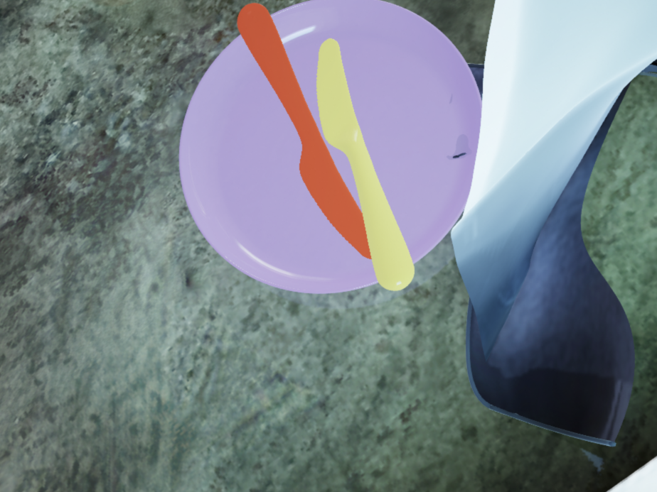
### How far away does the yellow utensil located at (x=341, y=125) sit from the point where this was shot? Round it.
roughly 64 centimeters

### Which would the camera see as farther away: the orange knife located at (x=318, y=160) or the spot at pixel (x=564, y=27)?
the orange knife located at (x=318, y=160)

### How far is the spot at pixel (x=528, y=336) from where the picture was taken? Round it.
roughly 58 centimeters

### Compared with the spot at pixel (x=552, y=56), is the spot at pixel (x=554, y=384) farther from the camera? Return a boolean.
true

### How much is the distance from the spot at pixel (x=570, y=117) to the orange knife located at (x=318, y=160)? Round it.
roughly 19 centimeters

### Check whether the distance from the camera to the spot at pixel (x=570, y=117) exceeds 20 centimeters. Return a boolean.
true

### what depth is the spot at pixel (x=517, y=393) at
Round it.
roughly 58 centimeters

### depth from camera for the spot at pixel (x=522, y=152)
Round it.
roughly 38 centimeters

